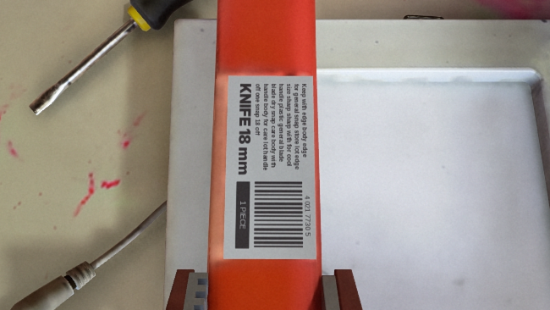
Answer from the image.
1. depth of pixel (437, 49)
9.3 inches
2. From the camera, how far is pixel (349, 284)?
4.9 inches
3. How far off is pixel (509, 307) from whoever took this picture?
8.2 inches
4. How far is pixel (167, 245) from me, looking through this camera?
8.1 inches
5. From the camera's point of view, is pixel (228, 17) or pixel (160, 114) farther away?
pixel (160, 114)
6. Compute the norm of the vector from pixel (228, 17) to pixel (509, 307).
5.7 inches
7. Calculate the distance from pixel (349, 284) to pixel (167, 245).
3.9 inches
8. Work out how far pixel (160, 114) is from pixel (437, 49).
4.9 inches
